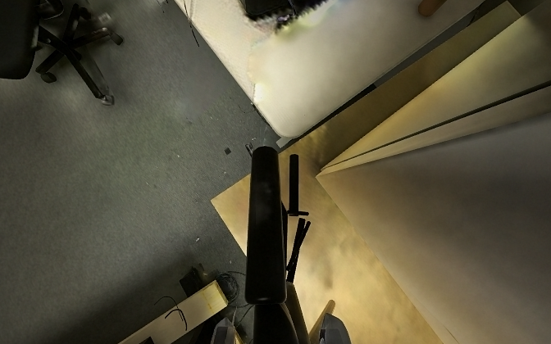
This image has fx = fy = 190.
(1) Along the viewing direction, how far away is pixel (391,265) in centimeters? Format: JSON
Solution: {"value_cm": 23.6}
(2) I want to know how far the office chair near (4,15) is from the camera. I need it in centimeters. Format: JSON
Solution: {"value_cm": 75.8}
(3) Which is at less depth: pixel (471,326) or pixel (484,160)? Format: JSON
Solution: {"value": "pixel (484,160)"}
(4) As seen in the photo, which lies farther from the camera: pixel (255,323) or pixel (524,333)? Format: JSON
Solution: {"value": "pixel (524,333)"}
(5) As seen in the photo, which lies farther from the camera: pixel (507,106) or pixel (451,205)? Format: JSON
Solution: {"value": "pixel (451,205)"}
(6) Between the office chair near (4,15) and pixel (484,160), what's the distance in centimeters? Format: JSON
Solution: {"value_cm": 153.3}
(7) For the log: distance between pixel (391,265) and pixel (507,106) in centimeters? Format: JSON
Solution: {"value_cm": 22.3}
